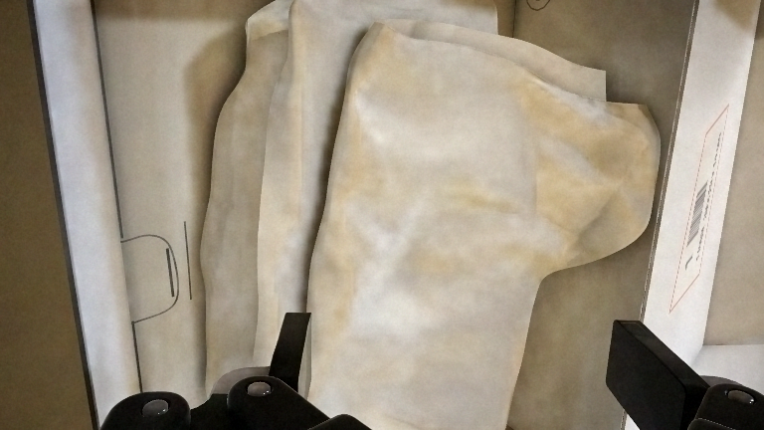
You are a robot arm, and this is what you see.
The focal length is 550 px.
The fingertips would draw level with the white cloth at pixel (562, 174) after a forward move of 17.9 cm.
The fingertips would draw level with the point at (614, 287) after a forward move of 19.4 cm.
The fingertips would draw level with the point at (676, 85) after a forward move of 17.1 cm.
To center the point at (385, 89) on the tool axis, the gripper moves 1.7 cm left and 7.0 cm up.
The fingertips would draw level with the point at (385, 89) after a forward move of 11.9 cm.
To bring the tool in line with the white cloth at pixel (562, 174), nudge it right.
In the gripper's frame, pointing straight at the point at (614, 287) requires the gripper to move down.
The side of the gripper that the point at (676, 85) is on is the right.
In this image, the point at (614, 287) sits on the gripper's right.
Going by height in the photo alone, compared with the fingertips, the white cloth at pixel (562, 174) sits higher.
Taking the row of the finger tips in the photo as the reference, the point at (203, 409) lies below it.
